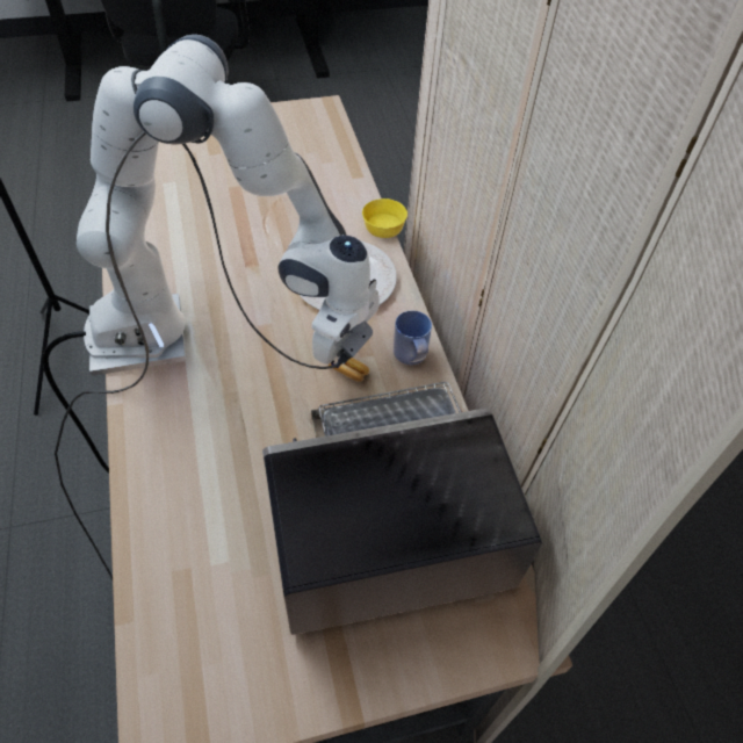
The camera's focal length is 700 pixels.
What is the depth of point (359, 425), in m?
1.355
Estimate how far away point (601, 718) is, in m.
1.878
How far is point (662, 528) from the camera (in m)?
0.737
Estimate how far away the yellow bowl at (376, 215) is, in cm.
187.2
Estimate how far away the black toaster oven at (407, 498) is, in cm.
116.0
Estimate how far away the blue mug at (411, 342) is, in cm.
159.8
